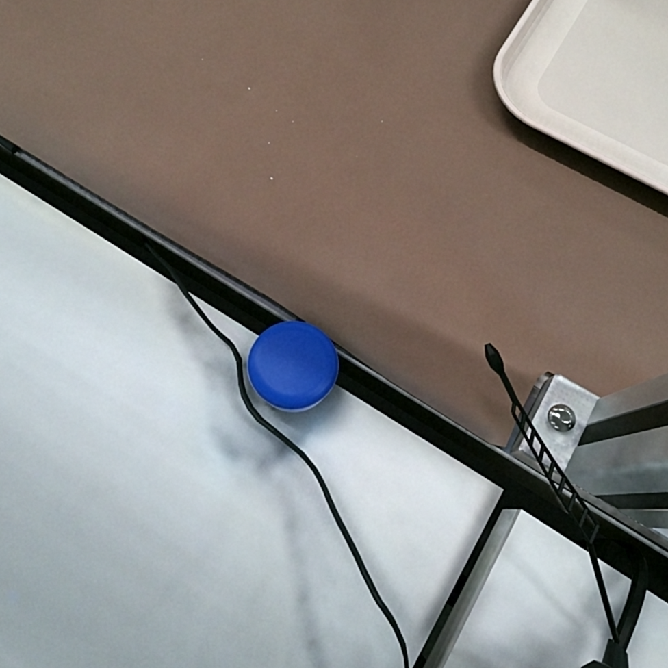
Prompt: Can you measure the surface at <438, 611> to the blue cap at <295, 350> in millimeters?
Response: around 122 millimetres

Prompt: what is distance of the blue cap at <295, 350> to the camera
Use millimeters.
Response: around 233 millimetres

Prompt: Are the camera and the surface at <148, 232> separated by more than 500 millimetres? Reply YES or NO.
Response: NO

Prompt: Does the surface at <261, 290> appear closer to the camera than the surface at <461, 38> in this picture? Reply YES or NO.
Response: YES

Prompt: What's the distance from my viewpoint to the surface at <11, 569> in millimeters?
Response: around 224 millimetres

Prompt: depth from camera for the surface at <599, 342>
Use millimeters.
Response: around 255 millimetres

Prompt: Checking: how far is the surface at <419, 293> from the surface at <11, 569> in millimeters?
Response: around 210 millimetres

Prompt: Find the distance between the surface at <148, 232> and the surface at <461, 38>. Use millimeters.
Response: around 204 millimetres

